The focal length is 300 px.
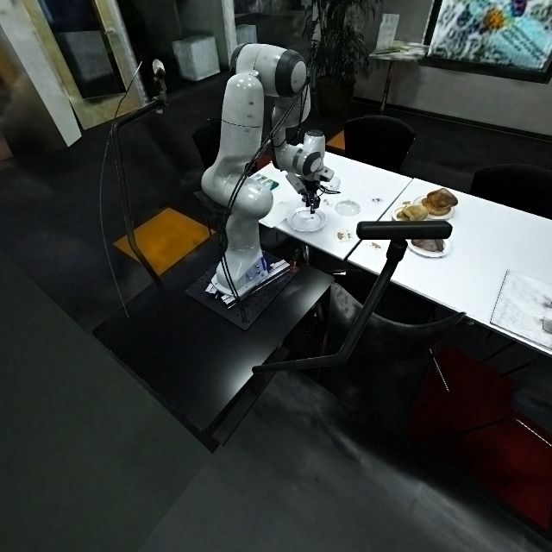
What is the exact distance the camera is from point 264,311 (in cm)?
109.9

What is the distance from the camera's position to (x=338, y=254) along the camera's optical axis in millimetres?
1292

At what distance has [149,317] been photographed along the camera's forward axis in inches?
43.23

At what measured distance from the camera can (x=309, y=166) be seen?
1.116 m

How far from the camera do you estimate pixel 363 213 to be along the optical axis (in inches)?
57.70

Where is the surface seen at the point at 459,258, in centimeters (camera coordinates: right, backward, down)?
(75.6, -124.5, -7.3)

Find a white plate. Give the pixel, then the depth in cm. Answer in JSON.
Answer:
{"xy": [293, 216], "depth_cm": 146.9}

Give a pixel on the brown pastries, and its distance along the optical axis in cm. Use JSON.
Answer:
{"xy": [436, 197], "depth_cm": 138.5}

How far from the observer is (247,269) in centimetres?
106.2

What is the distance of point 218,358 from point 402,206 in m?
1.108

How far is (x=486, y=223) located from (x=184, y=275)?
1362 millimetres

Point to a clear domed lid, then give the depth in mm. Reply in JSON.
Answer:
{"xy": [343, 208], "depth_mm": 1462}

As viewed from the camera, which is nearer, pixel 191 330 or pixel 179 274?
pixel 191 330

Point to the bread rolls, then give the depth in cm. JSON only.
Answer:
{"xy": [414, 213], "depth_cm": 134.3}

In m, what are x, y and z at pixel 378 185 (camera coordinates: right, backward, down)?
(0.547, -1.615, -0.482)

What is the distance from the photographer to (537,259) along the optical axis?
1.224 meters

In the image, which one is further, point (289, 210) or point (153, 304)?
point (289, 210)

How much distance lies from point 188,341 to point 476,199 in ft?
4.932

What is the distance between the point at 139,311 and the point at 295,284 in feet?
1.949

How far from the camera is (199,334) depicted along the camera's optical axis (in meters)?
1.046

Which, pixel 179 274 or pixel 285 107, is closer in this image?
pixel 285 107
